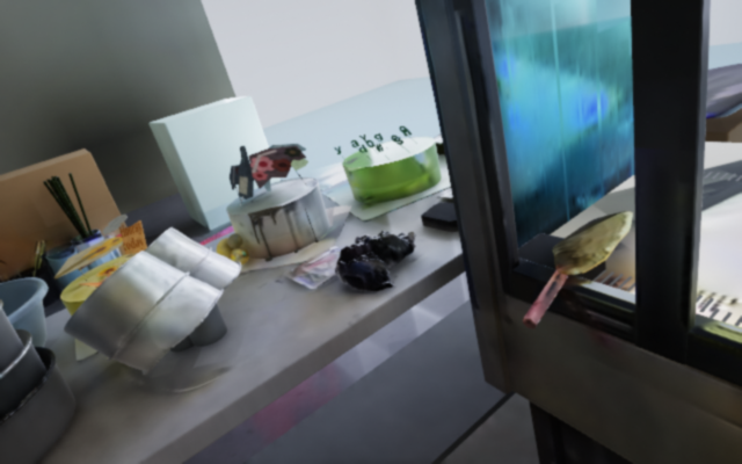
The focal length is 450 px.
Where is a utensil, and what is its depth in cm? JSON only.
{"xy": [602, 244], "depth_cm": 62.8}
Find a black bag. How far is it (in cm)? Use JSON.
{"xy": [380, 252], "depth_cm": 72.6}
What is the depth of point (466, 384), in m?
1.12
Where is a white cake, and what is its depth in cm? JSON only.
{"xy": [274, 238], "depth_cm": 88.4}
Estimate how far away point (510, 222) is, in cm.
64.0
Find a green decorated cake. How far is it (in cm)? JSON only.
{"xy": [386, 190], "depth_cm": 101.3}
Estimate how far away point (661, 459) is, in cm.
58.5
